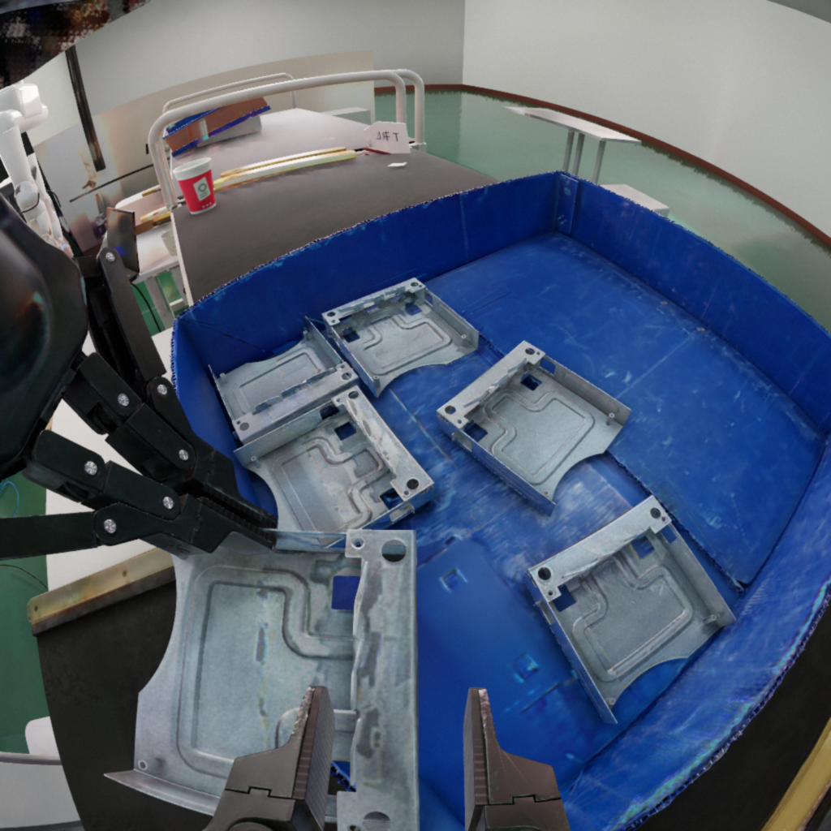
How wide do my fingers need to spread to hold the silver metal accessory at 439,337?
114 mm
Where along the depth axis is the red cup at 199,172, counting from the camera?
650 mm
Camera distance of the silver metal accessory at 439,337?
394 mm
